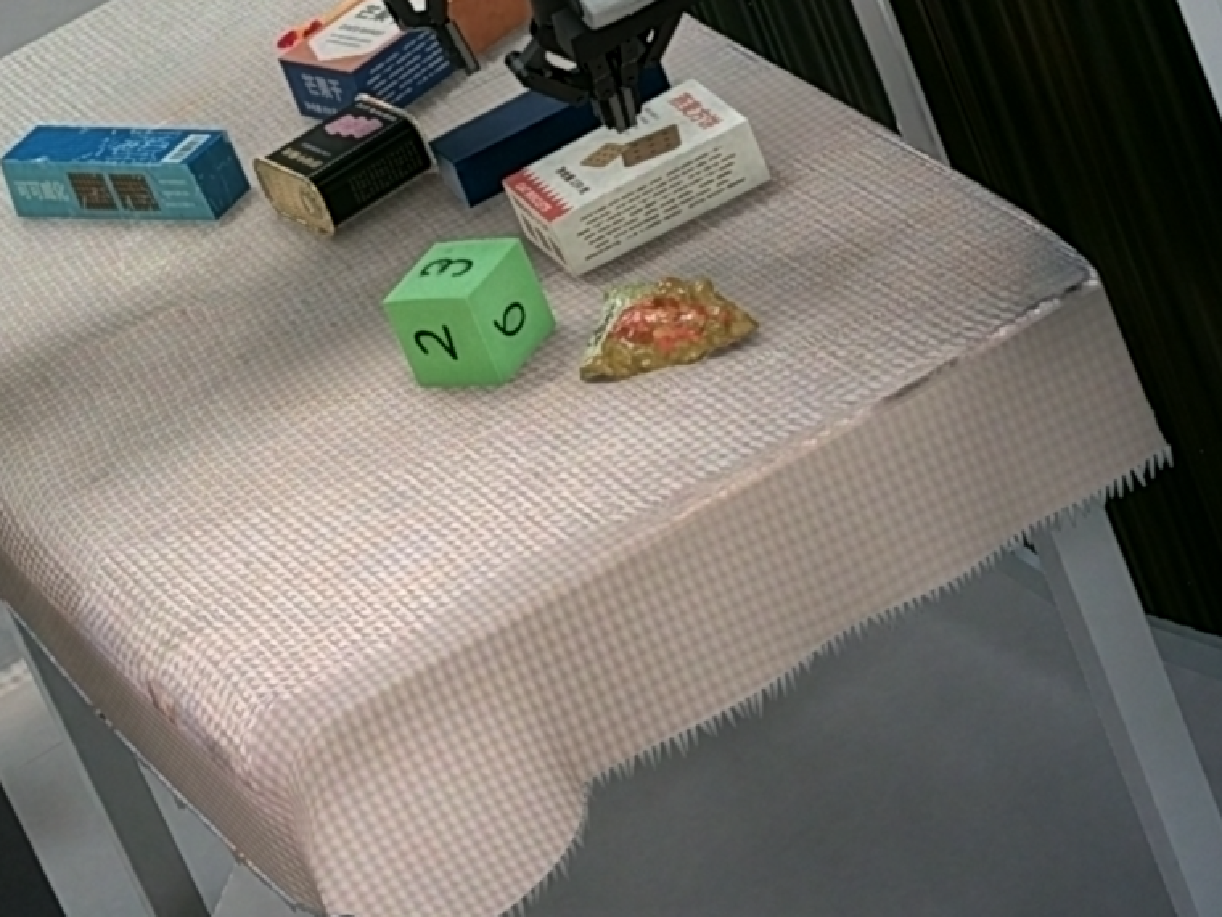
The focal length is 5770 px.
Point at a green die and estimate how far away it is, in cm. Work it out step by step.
Location: (457, 300)
Edge pixels: (400, 345), (540, 283)
Size in the image = sqrt((540 - 400)**2 + (345 - 283)**2) = 153 px
Real size ~ 9.8 cm
Distance from the camera = focal length * real size / size in the image = 5770 * 9.8 / 153 = 369.6 cm
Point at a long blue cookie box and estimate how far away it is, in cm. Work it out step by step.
Location: (76, 185)
Edge pixels: (123, 220), (125, 127)
Size in the image = sqrt((125 - 123)**2 + (220 - 127)**2) = 93 px
Real size ~ 6.7 cm
Distance from the camera = focal length * real size / size in the image = 5770 * 6.7 / 93 = 415.7 cm
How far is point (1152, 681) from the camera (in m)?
3.670
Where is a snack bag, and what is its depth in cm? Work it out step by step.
Location: (682, 325)
Edge pixels: (655, 285), (673, 366)
Size in the image = sqrt((673 - 655)**2 + (366 - 285)**2) = 83 px
Real size ~ 5.5 cm
Distance from the camera = focal length * real size / size in the image = 5770 * 5.5 / 83 = 382.3 cm
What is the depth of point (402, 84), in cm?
408.6
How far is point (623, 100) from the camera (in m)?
3.669
